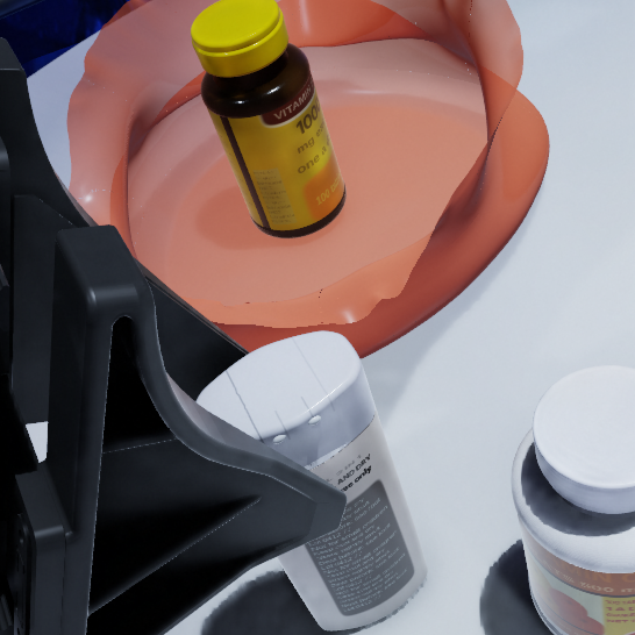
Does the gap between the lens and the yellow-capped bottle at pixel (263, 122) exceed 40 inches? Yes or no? no
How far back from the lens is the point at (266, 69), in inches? 16.0
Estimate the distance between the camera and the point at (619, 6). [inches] 21.0
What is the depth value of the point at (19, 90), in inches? 8.0
